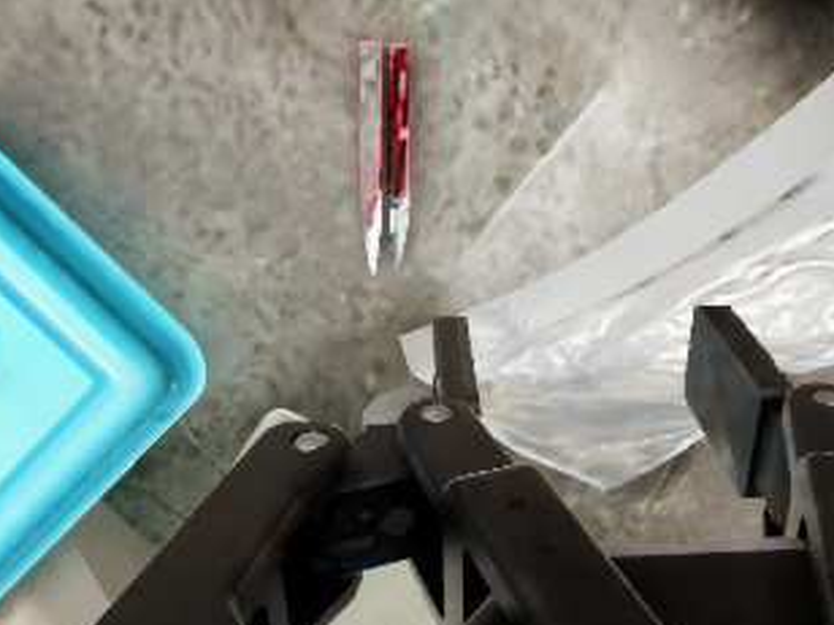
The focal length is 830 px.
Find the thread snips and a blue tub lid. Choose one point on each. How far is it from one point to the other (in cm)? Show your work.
Thread snips: at (369, 188), depth ≈ 36.7 cm
Blue tub lid: at (1, 317), depth ≈ 37.0 cm
Difference in the image plane ≈ 17.5 cm
Depth difference = 37.0 - 36.7 = 0.3 cm
Distance = √(difference in the image plane² + depth difference²) = √(17.5² + 0.3²) = 17.5 cm
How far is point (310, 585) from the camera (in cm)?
12.3
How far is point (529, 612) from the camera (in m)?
0.082
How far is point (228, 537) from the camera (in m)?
0.098
